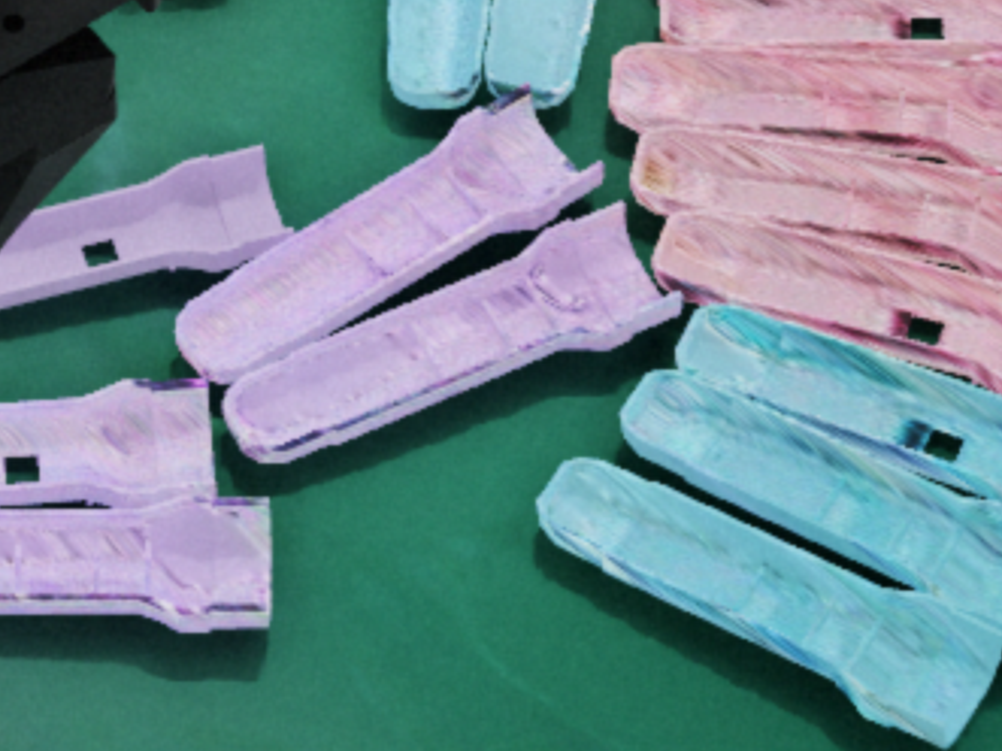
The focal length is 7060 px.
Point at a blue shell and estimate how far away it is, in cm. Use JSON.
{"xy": [903, 640], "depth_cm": 130.9}
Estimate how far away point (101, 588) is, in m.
1.314
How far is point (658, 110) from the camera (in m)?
1.384
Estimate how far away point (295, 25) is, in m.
1.398
